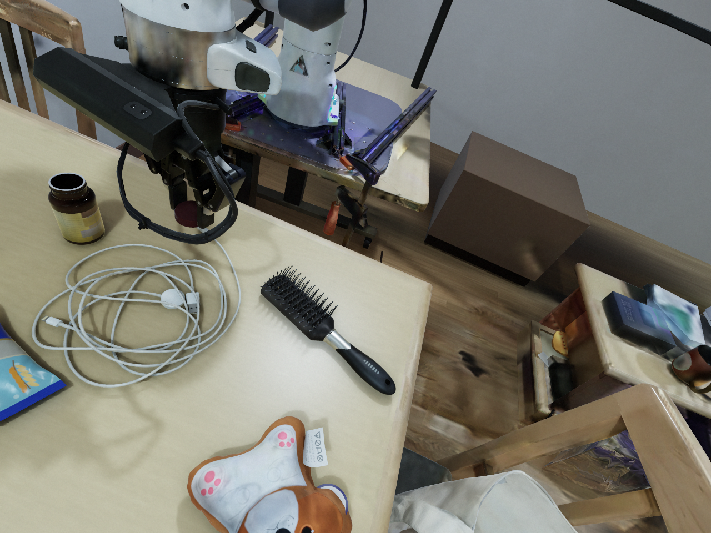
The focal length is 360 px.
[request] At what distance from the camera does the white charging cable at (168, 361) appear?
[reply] 393 millimeters, roughly.
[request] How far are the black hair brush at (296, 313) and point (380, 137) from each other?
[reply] Looks like 547 millimeters.
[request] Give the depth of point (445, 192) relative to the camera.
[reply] The camera is 1934 millimeters from point (445, 192).
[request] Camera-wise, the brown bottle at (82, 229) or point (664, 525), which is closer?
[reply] I'd say the brown bottle at (82, 229).
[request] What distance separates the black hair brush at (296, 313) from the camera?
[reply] Its depth is about 476 millimeters.
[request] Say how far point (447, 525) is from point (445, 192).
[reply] I'd say 1755 millimeters.
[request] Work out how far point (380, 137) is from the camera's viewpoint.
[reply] The camera is 857 millimeters from point (380, 137).
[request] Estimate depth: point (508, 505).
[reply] Approximately 441 millimeters.
